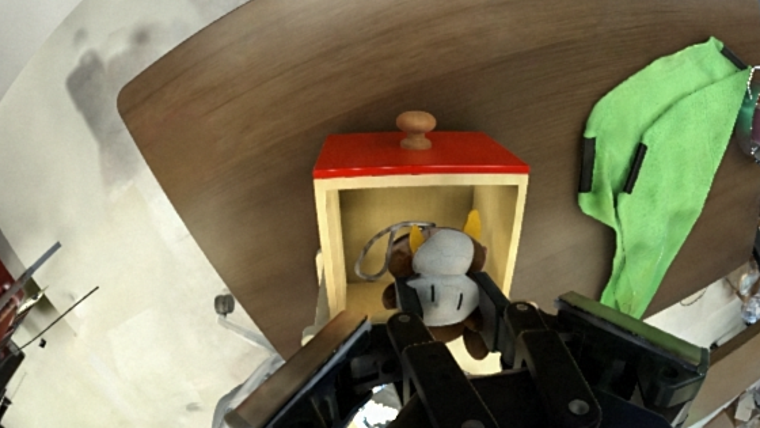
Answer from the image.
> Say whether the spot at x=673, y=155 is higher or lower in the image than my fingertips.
In the image, the spot at x=673, y=155 appears higher than the fingertips.
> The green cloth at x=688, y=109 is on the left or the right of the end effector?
Right, as far as I can tell.
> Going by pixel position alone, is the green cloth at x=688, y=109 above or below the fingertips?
The green cloth at x=688, y=109 appears above the fingertips in the shot.
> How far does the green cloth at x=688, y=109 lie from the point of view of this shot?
Its depth is about 247 mm.
